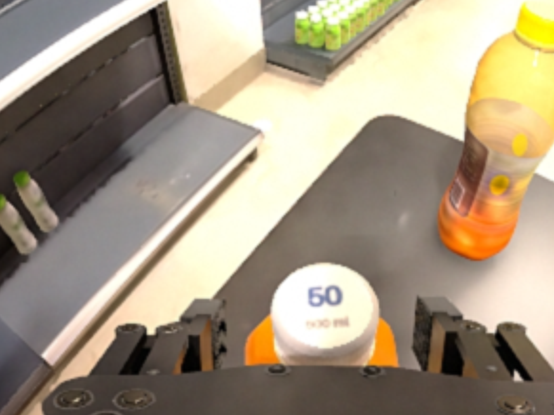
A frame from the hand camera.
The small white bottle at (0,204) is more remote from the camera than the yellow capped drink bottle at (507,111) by 0.8 m.
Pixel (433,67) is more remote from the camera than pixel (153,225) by 0.7 m.
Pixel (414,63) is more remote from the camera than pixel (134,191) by 0.6 m.
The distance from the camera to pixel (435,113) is 1.7 m.
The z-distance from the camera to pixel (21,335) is 1.1 m.
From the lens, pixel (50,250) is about 1.2 m away.
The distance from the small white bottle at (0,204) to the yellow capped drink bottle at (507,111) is 1.2 m.
